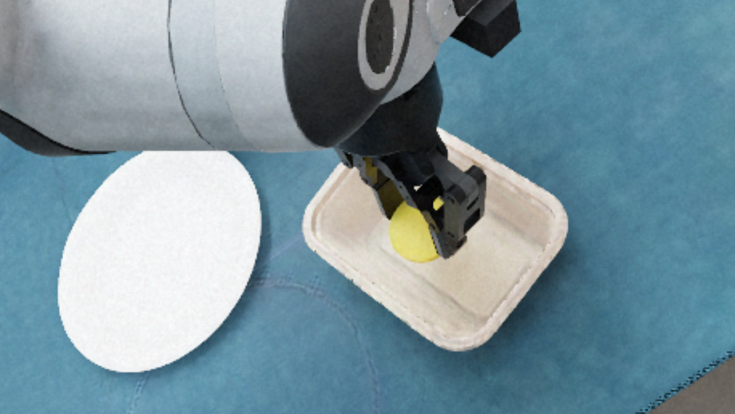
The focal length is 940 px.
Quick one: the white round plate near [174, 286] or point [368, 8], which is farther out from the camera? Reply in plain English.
It's the white round plate near [174, 286].
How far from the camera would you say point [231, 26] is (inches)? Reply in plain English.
Its depth is about 13.7 inches.
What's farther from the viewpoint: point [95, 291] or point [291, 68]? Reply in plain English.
Point [95, 291], it's more distant.
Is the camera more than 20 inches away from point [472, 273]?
yes
